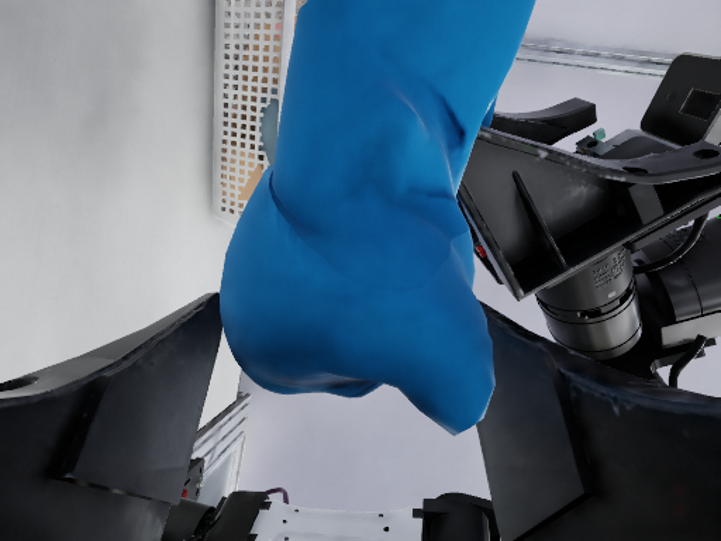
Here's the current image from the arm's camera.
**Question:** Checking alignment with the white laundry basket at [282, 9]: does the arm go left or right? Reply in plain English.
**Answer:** Pretty sure it's left.

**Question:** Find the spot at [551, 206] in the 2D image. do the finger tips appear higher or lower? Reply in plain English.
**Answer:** In the 2D image, the finger tips appear lower than the spot at [551, 206].

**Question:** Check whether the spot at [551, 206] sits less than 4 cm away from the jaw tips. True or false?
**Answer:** false

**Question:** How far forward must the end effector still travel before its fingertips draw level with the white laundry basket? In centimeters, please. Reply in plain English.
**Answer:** Estimated 38.2 cm.

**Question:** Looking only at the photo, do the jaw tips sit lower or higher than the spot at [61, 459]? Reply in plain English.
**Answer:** In the photo, the jaw tips appear higher than the spot at [61, 459].

